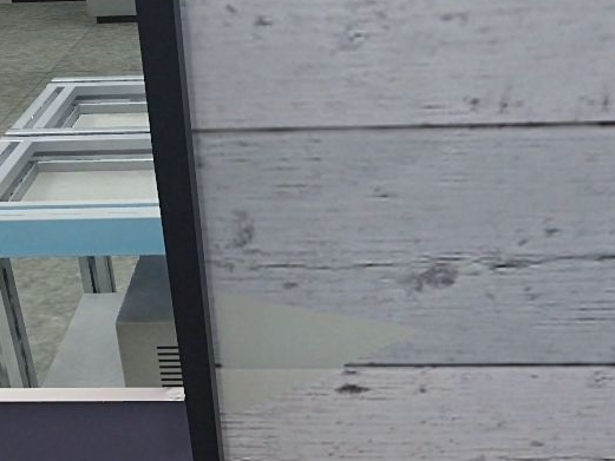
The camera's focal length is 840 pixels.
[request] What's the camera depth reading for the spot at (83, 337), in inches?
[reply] 45.4
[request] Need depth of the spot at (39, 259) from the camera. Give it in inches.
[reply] 68.6
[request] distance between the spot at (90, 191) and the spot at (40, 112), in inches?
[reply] 7.8
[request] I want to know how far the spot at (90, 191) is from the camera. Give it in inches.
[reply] 35.6
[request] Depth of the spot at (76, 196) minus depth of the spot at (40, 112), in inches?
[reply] -5.8
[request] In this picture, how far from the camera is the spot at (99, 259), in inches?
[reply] 48.4
